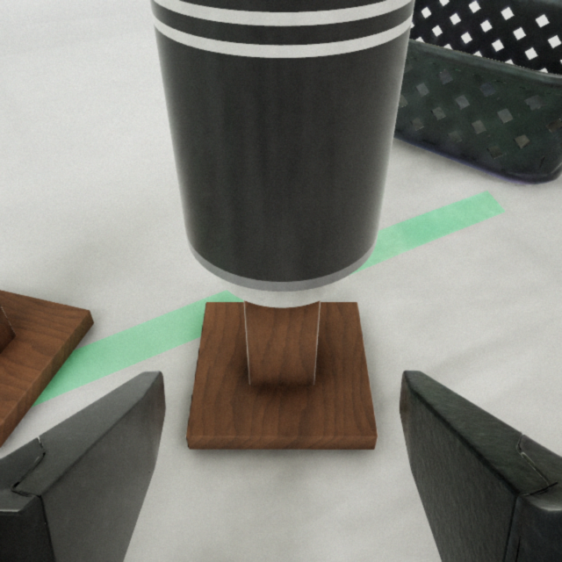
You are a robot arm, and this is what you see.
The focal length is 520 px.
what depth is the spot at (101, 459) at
0.085 metres
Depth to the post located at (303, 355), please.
0.164 metres
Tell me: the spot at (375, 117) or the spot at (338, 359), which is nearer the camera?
The spot at (375, 117)
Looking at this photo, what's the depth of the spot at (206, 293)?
0.220 metres
